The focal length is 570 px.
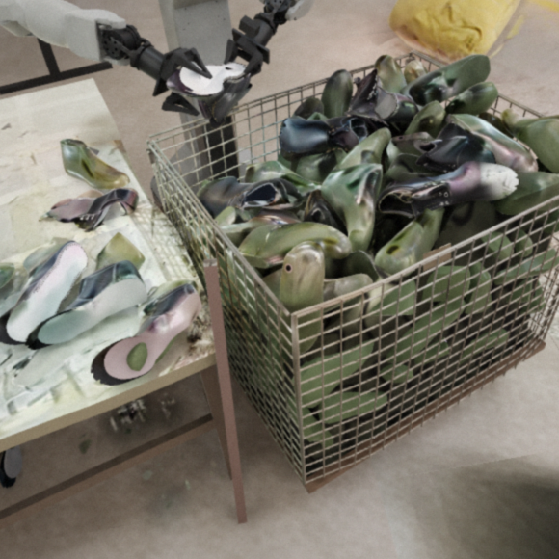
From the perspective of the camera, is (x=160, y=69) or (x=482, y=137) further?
(x=482, y=137)

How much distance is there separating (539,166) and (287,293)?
0.900m

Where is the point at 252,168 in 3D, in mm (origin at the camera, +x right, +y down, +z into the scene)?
(-82, -333, 1711)

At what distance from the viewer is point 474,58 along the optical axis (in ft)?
5.498

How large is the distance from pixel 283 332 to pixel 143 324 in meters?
0.342

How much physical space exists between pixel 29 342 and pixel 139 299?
27.8 centimetres

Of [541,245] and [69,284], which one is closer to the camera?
[69,284]

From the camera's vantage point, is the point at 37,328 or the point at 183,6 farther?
the point at 183,6

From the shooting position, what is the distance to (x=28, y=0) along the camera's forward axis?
1403 millimetres

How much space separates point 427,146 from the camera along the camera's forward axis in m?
1.543

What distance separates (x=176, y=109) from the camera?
1273mm

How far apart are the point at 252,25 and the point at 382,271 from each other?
0.637 m

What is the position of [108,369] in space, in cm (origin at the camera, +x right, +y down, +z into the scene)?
(-38.5, 20.3, 128.4)

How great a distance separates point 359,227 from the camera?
1336 millimetres

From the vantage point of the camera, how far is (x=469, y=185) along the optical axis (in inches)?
52.83

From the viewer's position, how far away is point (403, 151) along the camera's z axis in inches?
62.82

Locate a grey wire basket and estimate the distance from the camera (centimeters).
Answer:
(492, 373), 180.6 centimeters

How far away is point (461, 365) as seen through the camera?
182.9 centimetres
